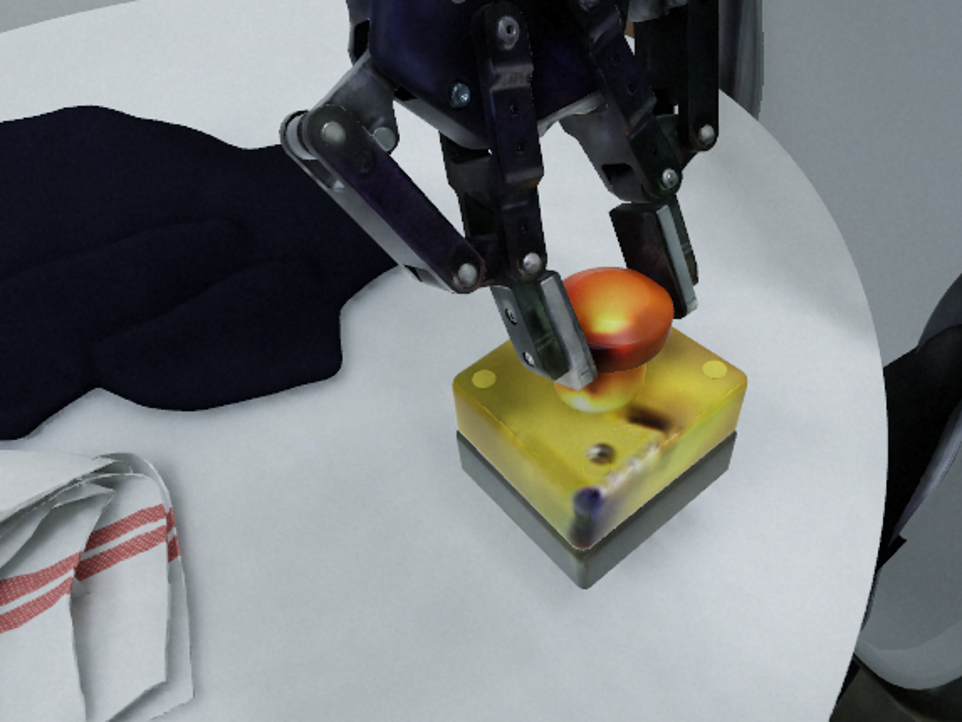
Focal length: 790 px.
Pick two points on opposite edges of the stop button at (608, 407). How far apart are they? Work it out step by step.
Real size ≈ 9.2 cm
Endpoints: (498, 507), (688, 336)
Size in pixels = √((688 - 498)² + (507 - 336)²) = 256 px
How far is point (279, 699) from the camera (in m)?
0.307
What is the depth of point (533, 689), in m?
0.303
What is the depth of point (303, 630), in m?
0.326
